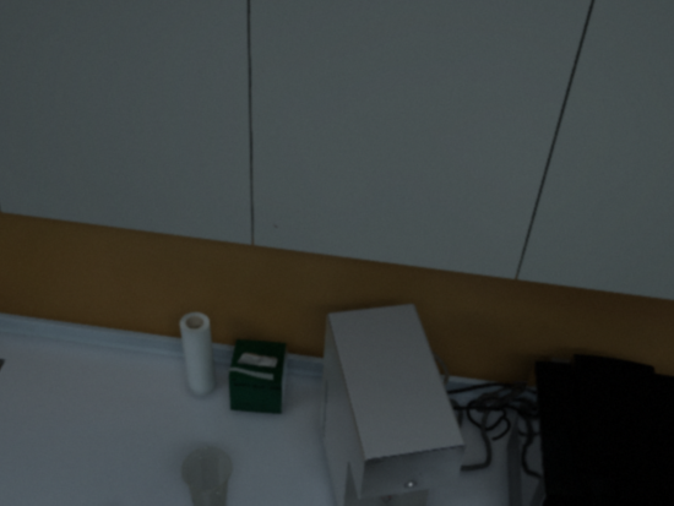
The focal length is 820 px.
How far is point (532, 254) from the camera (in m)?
1.22
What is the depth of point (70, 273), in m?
1.86
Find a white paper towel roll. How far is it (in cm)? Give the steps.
Position in the image: (200, 336)
Edges: (183, 355), (213, 352)
Size in the image = sqrt((213 - 183)**2 + (355 - 352)**2) = 30 px
Actual size ~ 6.5 cm
Depth = focal length * actual size / size in the image = 820 * 6.5 / 30 = 177.7 cm
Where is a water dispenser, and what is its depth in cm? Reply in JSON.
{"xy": [396, 401], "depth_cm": 142.7}
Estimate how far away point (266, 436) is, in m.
1.81
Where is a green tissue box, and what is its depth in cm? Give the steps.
Position in the image: (267, 382)
Edges: (253, 411), (259, 340)
Size in the image = sqrt((259 - 253)**2 + (411 - 340)**2) = 71 px
Actual size ~ 15.8 cm
Depth = focal length * actual size / size in the image = 820 * 15.8 / 71 = 182.5 cm
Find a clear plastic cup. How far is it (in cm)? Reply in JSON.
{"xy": [212, 482], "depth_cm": 168.1}
